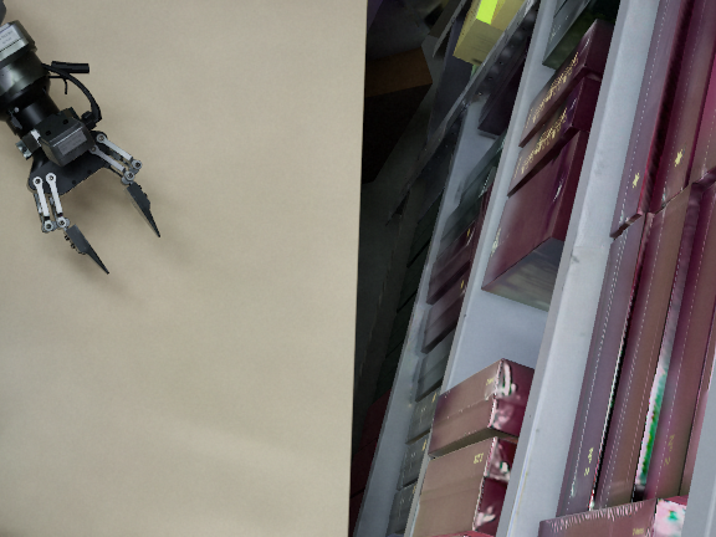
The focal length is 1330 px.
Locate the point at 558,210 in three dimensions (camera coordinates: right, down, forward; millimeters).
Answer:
(174, -50, 1156)

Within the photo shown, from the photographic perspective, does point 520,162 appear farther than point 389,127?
No

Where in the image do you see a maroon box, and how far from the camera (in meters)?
[706,238], 0.827 meters

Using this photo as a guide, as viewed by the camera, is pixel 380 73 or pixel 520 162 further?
pixel 380 73

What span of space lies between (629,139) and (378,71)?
3.004 feet

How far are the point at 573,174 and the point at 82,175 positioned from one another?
491 mm

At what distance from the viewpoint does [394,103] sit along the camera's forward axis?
1953 millimetres

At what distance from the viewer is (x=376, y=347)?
2.06m

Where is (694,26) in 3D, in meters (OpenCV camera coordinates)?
(0.246, -0.177, 0.981)

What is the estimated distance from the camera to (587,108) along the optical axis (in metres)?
1.21

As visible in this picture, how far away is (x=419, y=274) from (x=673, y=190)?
1.06 m

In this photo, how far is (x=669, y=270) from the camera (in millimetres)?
858

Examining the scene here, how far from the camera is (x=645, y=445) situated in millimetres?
812

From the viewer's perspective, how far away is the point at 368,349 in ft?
6.74

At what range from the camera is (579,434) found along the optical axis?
0.94 meters

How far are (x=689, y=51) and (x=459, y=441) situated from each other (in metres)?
0.41

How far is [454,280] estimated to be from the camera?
5.211 feet

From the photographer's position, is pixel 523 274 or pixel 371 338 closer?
pixel 523 274
